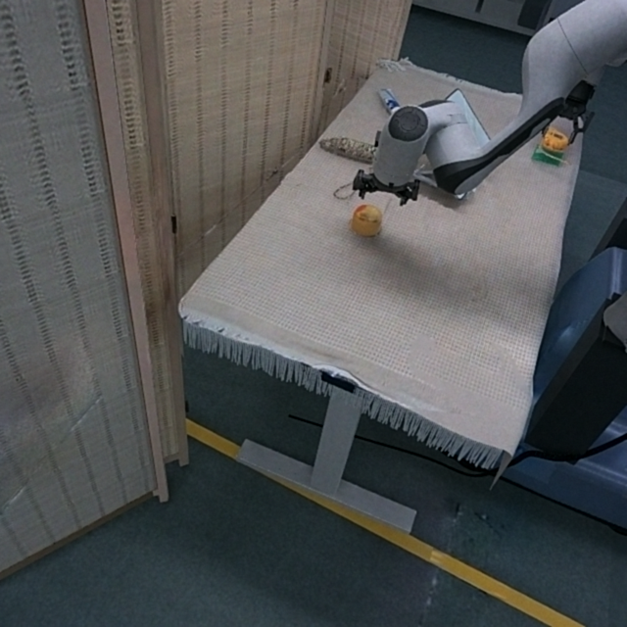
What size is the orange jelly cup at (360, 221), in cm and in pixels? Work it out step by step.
True size ~ 8.3 cm
Endpoints: (348, 221), (381, 221)
Apparent size = 381 - 348 = 33 px
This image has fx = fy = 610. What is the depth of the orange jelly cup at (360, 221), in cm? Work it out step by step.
Depth = focal length * true size / apparent size = 610 * 8.3 / 33 = 153.4 cm
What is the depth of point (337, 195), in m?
1.572
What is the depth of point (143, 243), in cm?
118.1
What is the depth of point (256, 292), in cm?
130.3
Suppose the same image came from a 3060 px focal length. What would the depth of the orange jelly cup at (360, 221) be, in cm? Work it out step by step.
Depth = focal length * true size / apparent size = 3060 * 8.3 / 33 = 769.6 cm
